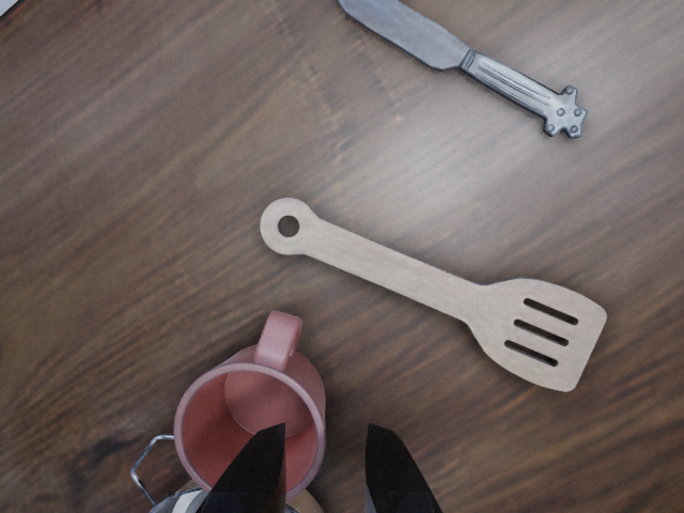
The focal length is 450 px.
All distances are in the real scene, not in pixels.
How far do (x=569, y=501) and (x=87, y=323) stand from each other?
0.244m

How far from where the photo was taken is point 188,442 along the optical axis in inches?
7.11

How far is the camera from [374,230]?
0.663 ft

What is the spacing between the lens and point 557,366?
194mm

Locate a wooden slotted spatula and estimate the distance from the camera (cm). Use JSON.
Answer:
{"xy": [363, 255], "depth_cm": 19.6}

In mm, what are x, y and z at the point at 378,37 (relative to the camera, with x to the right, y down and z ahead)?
(16, -92, 191)

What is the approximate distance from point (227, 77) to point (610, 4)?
0.161 metres

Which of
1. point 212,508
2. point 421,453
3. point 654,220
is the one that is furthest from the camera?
point 421,453

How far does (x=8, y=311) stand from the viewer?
8.74 inches

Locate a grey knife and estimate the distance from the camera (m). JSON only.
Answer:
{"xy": [423, 49], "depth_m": 0.187}

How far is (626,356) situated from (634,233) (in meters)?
0.055

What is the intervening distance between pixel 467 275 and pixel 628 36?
0.116 m

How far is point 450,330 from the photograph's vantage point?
0.674ft

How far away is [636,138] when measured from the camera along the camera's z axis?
188mm

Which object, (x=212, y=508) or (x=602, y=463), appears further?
(x=602, y=463)

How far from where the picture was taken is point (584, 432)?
207 millimetres

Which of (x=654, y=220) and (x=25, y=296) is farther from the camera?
(x=25, y=296)

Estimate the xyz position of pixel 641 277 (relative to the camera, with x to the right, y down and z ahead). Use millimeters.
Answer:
(129, 9, 195)

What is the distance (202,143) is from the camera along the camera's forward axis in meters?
0.203
